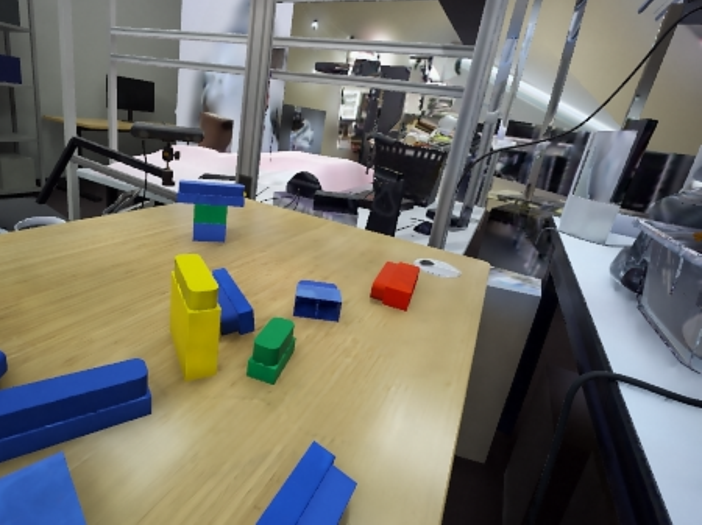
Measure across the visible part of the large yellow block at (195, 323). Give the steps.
Physical size ≈ 12.9 cm
Endpoints: (195, 253), (195, 378)
Apparent size = 378 - 253 = 125 px
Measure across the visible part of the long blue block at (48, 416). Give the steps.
Physical size ≈ 4.9 cm
Endpoints: (37, 381), (57, 443)
Apparent size = √((57 - 37)² + (443 - 381)²) = 65 px
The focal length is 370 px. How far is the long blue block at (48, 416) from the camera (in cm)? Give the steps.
Distance = focal length · physical size / apparent size = 370 · 4.9 / 65 = 27.9 cm
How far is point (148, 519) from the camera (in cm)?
24.1
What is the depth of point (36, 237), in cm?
65.3
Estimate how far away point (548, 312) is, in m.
1.256
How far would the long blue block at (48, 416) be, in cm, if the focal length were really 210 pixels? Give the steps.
Distance = focal length · physical size / apparent size = 210 · 4.9 / 65 = 15.8 cm
